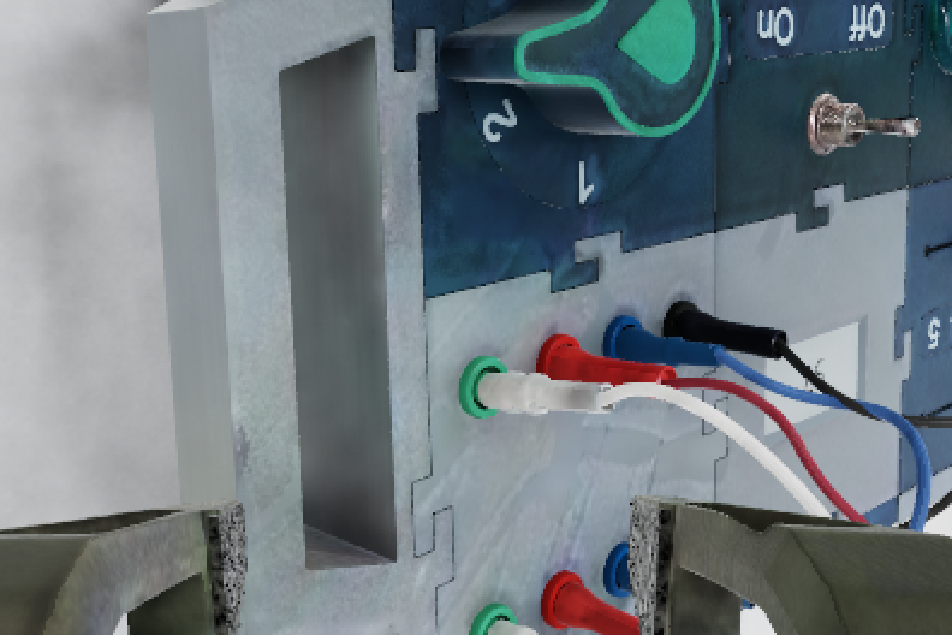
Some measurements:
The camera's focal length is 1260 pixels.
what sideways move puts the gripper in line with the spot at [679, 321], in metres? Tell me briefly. Looks like 0.059 meters right.
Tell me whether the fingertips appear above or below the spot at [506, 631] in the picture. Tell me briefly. In the picture, the fingertips are above the spot at [506, 631].
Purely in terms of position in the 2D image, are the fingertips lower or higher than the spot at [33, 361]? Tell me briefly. The fingertips are lower in the 2D image.
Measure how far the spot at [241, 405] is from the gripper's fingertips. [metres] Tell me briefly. 0.057 meters in a straight line.
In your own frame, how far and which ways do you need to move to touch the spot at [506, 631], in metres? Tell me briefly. 0.015 meters right, 0.057 meters down and 0.078 meters forward to reach the spot at [506, 631].
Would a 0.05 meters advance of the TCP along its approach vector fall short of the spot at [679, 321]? Yes.
